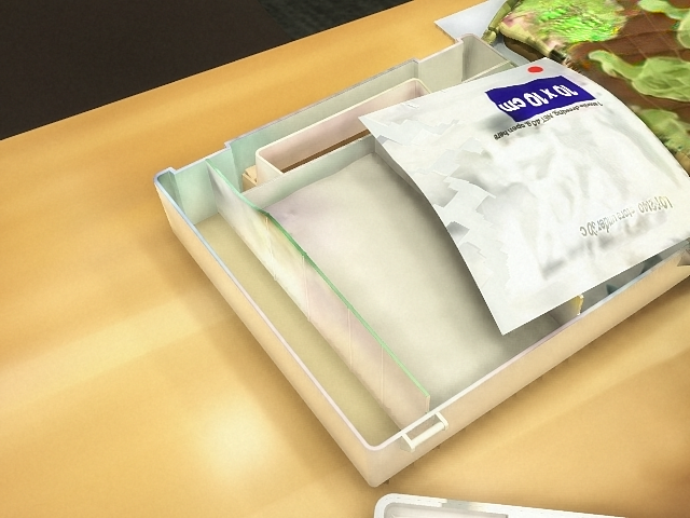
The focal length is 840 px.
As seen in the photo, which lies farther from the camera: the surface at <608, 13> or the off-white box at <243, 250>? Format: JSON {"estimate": "surface at <608, 13>"}
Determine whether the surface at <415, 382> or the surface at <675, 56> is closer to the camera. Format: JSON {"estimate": "surface at <415, 382>"}
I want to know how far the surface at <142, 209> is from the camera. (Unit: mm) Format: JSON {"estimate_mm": 494}
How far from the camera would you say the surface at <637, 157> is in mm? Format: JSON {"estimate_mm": 421}
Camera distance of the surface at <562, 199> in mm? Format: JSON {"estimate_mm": 404}
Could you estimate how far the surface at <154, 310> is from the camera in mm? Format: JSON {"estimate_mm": 446}
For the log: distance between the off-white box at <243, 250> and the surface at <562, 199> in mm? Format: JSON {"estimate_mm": 176}
